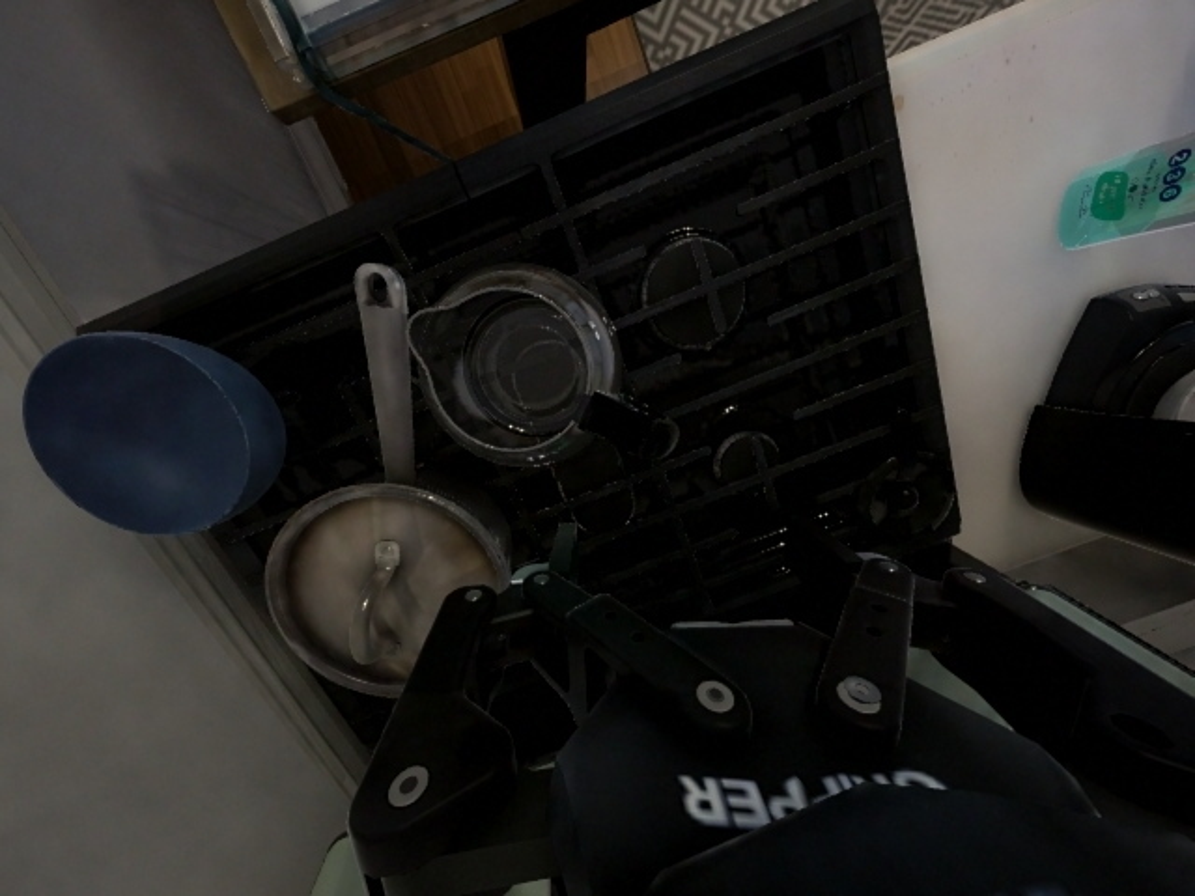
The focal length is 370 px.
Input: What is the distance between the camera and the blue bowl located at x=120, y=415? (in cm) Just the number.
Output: 33.2
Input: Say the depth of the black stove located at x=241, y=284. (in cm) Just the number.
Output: 32.9
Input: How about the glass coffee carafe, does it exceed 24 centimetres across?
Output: No
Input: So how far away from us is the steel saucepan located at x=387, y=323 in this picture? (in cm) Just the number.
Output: 24.1
